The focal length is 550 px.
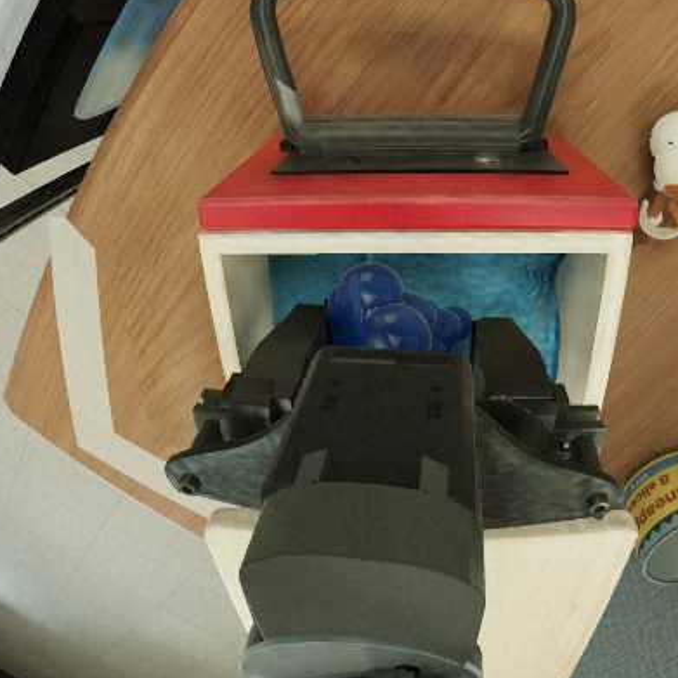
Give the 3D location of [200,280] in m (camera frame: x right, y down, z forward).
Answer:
(-0.063, -0.026, 0.245)

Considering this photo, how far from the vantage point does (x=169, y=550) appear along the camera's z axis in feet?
4.988

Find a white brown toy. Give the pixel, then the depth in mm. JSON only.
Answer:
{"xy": [677, 153], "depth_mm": 161}

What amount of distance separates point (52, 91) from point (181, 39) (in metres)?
0.293

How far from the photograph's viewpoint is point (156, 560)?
156.7 centimetres

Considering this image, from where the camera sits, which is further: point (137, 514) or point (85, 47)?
point (137, 514)

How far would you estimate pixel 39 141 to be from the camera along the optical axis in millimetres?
439

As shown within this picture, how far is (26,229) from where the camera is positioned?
3.333ft

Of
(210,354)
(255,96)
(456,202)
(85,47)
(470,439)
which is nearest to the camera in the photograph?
(470,439)

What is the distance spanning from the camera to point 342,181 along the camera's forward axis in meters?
0.141

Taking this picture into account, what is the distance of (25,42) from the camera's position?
0.741ft

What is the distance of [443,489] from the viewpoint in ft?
0.221

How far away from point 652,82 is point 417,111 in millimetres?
95

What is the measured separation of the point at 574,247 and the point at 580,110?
9.2cm

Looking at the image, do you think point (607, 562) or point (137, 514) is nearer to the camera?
point (607, 562)

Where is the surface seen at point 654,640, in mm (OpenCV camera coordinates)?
(186, 198, 272)

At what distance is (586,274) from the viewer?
145 mm

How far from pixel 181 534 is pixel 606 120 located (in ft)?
5.036
